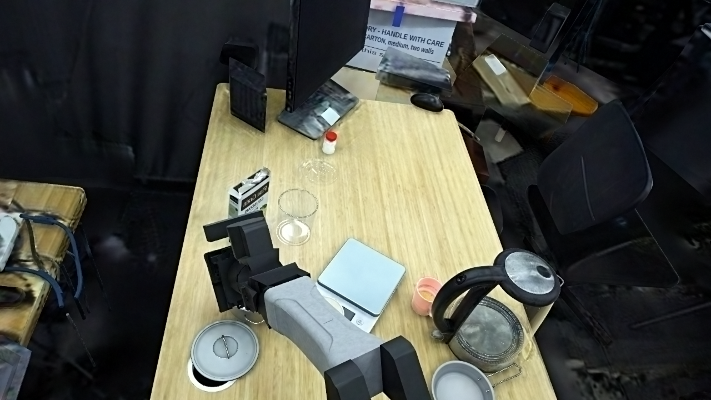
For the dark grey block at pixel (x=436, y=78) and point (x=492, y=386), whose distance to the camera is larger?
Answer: The dark grey block at pixel (x=436, y=78) is more distant.
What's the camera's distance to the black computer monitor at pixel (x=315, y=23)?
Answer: 1.13 metres or so.
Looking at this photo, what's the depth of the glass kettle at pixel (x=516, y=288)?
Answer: I'd say 0.83 metres.
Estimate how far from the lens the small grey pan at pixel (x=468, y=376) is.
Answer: About 0.95 metres from the camera.
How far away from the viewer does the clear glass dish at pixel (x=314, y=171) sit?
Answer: It's roughly 1.26 metres from the lens.
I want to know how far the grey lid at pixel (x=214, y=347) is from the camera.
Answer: Maybe 0.89 metres.
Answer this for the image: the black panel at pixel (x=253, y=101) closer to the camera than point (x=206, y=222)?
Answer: no
